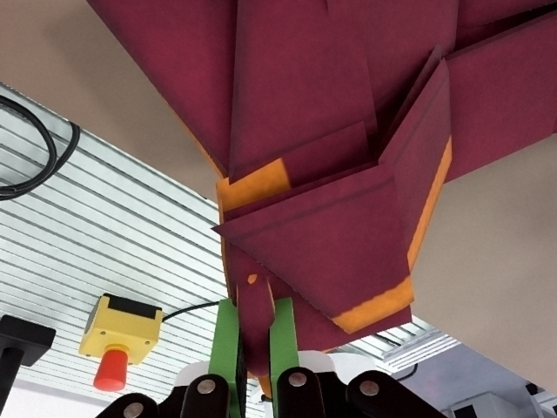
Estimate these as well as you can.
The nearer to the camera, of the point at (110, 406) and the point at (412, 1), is the point at (110, 406).
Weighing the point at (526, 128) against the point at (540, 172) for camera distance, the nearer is the point at (526, 128).
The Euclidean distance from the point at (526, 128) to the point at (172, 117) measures 0.188 meters.
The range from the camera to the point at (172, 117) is 0.224 meters.
